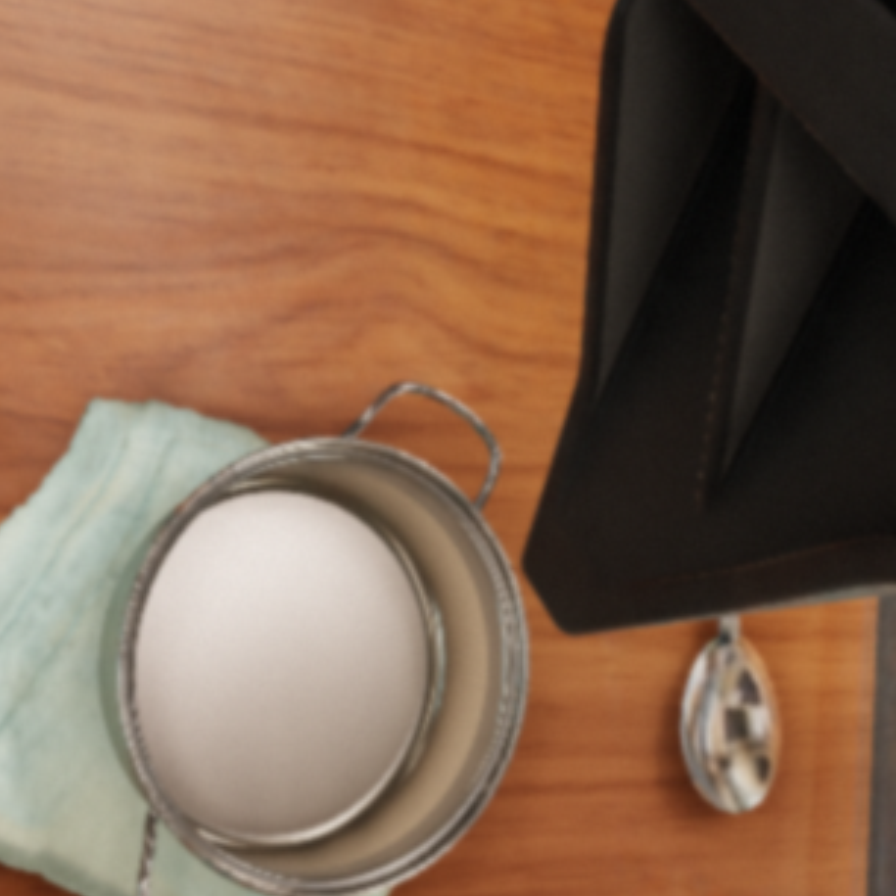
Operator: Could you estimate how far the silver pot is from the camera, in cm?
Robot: 45.8 cm
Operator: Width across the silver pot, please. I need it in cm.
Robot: 9.8 cm
